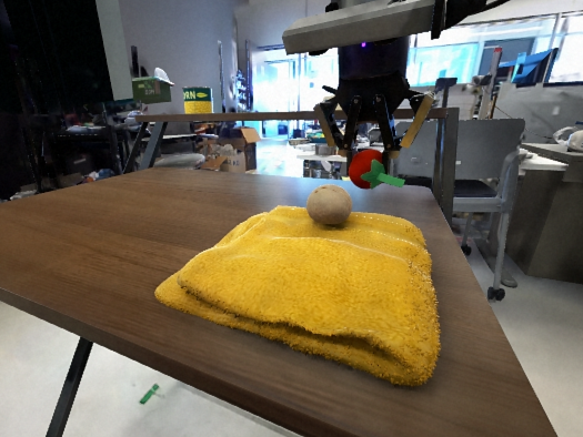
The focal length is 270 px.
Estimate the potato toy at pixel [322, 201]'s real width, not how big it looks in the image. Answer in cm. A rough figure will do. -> 4 centimeters
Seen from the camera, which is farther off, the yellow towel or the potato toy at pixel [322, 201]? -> The potato toy
